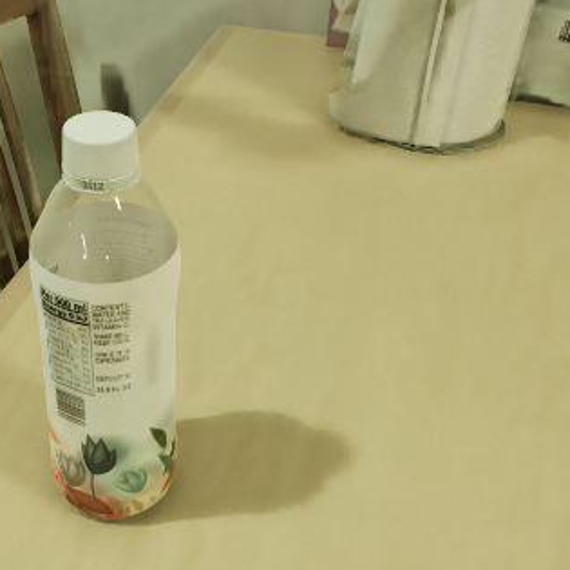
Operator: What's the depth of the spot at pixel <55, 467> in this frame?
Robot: ~0.406 m.
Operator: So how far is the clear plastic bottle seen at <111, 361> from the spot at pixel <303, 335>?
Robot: ~0.218 m.
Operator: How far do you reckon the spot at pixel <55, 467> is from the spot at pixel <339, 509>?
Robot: ~0.149 m.
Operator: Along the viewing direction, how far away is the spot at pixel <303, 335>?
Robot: ~0.546 m.
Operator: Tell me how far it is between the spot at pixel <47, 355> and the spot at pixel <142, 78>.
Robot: ~0.819 m.
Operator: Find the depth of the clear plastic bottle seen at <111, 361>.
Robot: ~0.346 m.
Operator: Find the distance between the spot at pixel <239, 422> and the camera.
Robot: ~0.478 m.
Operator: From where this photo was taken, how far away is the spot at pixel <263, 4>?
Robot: ~1.015 m.
